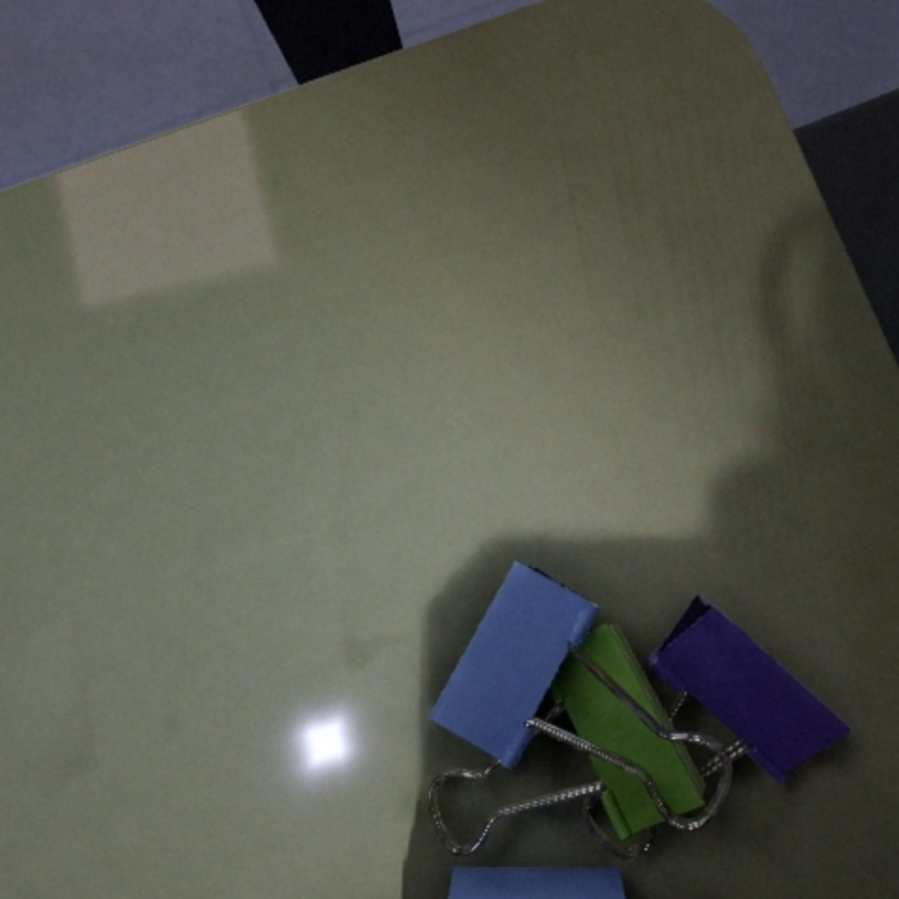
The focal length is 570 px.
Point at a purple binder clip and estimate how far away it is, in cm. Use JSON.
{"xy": [704, 657], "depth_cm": 10.6}
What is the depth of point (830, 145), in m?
0.446
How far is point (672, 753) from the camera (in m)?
0.095
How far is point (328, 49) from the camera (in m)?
0.206
